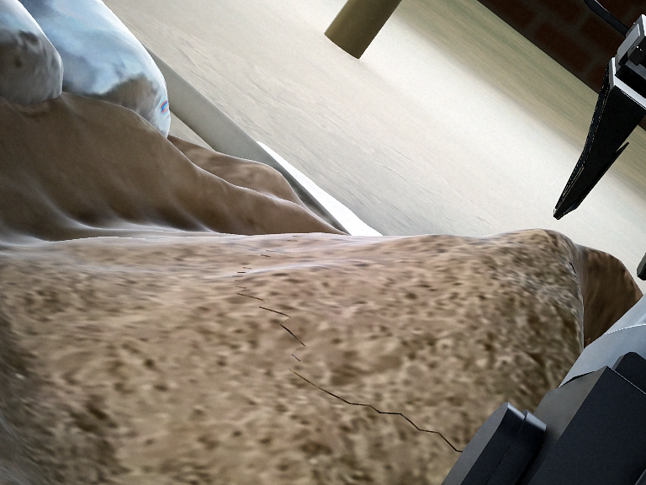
The straight-line distance between the spot at pixel (203, 323) and the rough brown mound at (340, 348) is 7.3 cm.
The actual distance between the spot at pixel (337, 380) and the spot at pixel (558, 364) is close to 12.0 cm.
The camera depth at the rough brown mound at (340, 348) is 98.0 cm.
Measured from the camera, the farther of the spot at pixel (612, 312) and the spot at pixel (558, 364) is the spot at pixel (612, 312).
The z-distance from the camera to the spot at pixel (58, 458) is 87.7 cm.
From where the picture was taken, the spot at pixel (627, 61) is about 92.6 cm away.
The camera depth at the spot at pixel (217, 414) is 92.8 cm.
